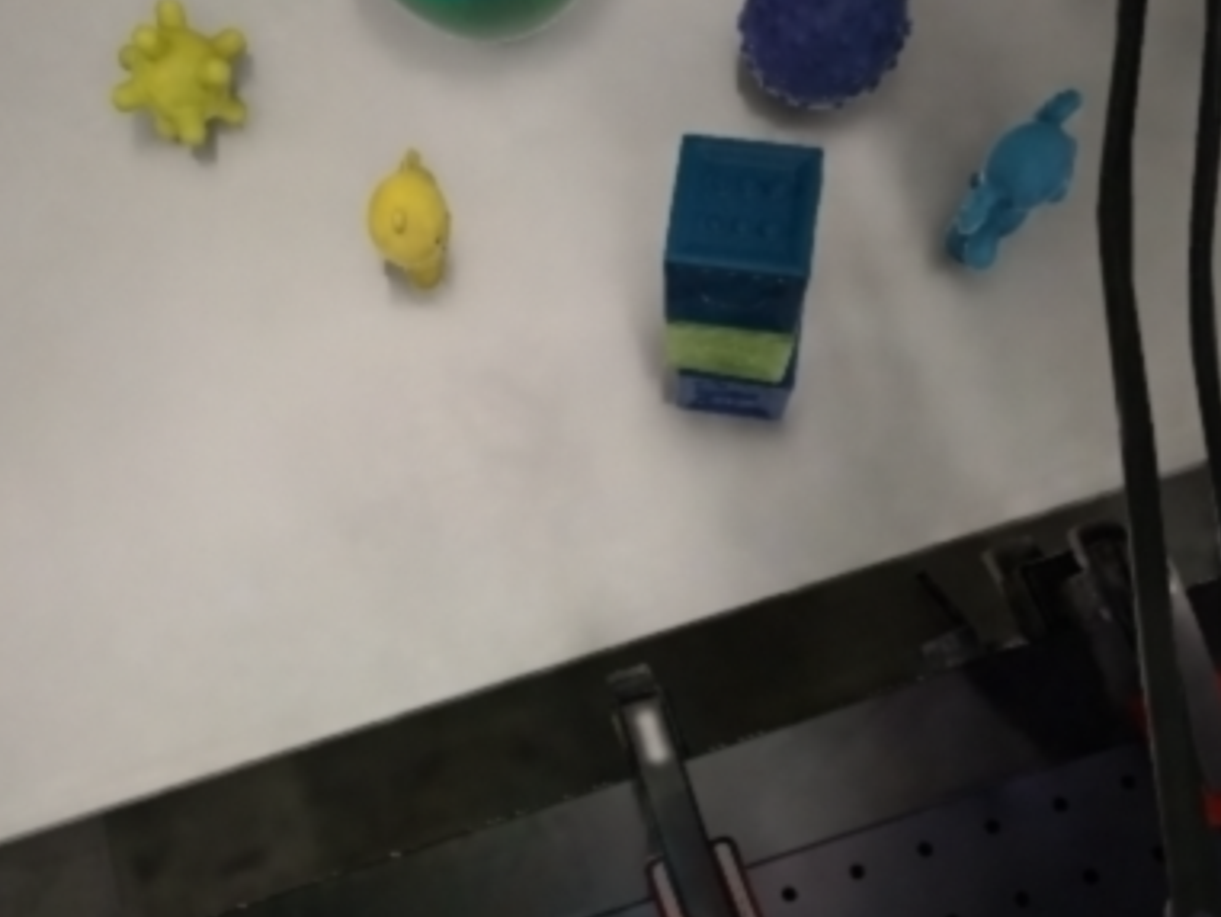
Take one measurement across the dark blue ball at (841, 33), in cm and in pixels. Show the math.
Actual size: about 8.1 cm
Endpoints: (741, 33), (909, 33)
Size in the image = 909 - 741 = 168 px
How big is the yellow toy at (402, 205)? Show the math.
Actual size: about 4.2 cm
Endpoints: (378, 184), (445, 244)
Size in the image = sqrt((445 - 378)^2 + (244 - 184)^2) = 90 px
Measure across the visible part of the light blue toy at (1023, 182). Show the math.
Actual size: about 3.3 cm
Endpoints: (991, 147), (1041, 202)
Size in the image = sqrt((1041 - 991)^2 + (202 - 147)^2) = 74 px
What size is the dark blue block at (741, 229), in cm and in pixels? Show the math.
Actual size: about 7.4 cm
Endpoints: (728, 326), (753, 141)
Size in the image = sqrt((753 - 728)^2 + (326 - 141)^2) = 187 px
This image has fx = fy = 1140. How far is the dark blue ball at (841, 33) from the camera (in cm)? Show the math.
Depth = focal length * actual size / size in the image = 1140 * 8.1 / 168 = 55.0 cm
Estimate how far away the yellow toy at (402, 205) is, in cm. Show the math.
Depth = focal length * actual size / size in the image = 1140 * 4.2 / 90 = 53.2 cm
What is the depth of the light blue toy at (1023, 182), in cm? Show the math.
Depth = focal length * actual size / size in the image = 1140 * 3.3 / 74 = 50.8 cm
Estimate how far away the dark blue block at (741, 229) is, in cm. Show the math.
Depth = focal length * actual size / size in the image = 1140 * 7.4 / 187 = 45.1 cm
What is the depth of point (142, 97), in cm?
60.1
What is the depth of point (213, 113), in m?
0.620
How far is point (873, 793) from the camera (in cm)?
42.5
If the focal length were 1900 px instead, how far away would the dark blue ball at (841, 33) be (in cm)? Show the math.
Depth = focal length * actual size / size in the image = 1900 * 8.1 / 168 = 91.6 cm
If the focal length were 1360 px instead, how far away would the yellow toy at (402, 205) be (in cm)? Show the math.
Depth = focal length * actual size / size in the image = 1360 * 4.2 / 90 = 63.5 cm
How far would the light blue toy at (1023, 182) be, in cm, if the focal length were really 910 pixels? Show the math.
Depth = focal length * actual size / size in the image = 910 * 3.3 / 74 = 40.6 cm
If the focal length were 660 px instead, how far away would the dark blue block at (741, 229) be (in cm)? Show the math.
Depth = focal length * actual size / size in the image = 660 * 7.4 / 187 = 26.1 cm
